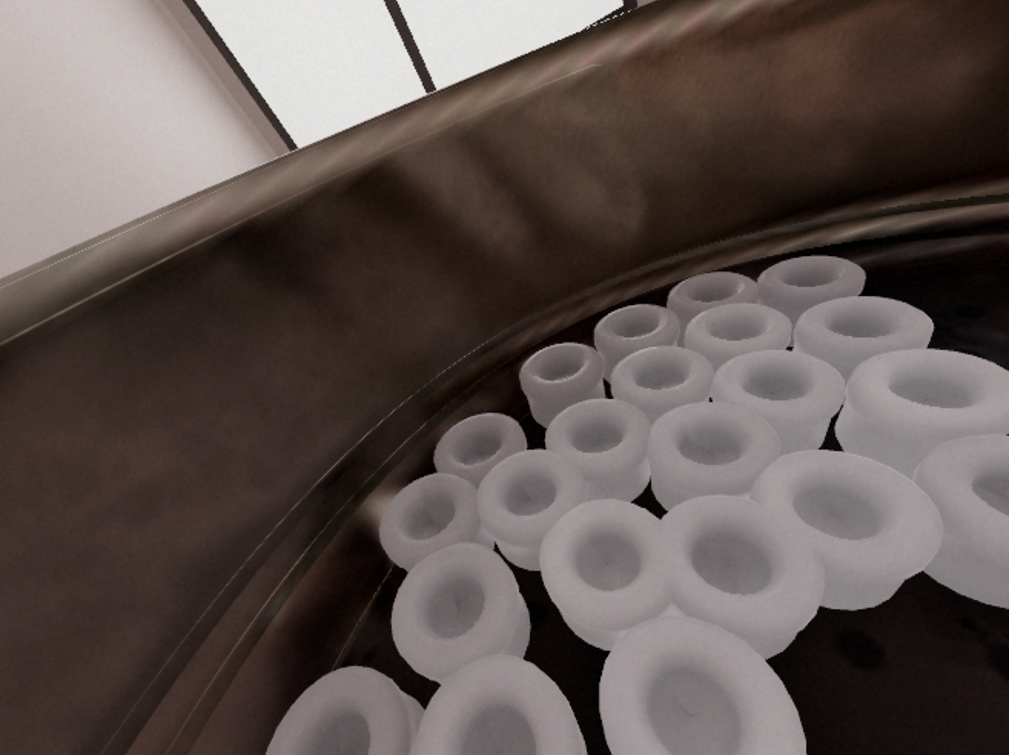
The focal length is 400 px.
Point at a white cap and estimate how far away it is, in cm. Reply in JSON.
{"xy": [444, 524], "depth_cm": 8.9}
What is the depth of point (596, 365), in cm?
10.7
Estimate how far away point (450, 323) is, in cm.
10.9
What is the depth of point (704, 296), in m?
0.123
